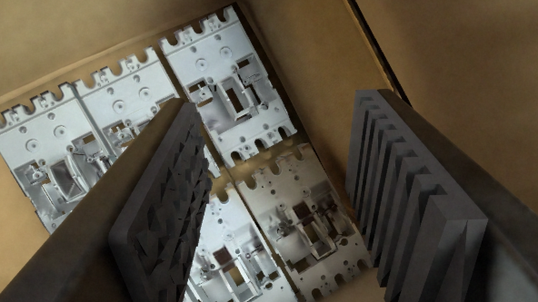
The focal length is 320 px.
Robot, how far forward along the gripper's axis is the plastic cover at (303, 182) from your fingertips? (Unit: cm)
17.0 cm.

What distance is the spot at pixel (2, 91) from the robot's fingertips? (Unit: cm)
31.5 cm.

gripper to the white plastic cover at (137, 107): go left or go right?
Left.

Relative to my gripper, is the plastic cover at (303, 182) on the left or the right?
Right.

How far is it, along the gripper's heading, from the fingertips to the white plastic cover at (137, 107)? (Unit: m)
0.202 m.

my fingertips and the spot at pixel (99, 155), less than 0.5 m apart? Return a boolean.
True

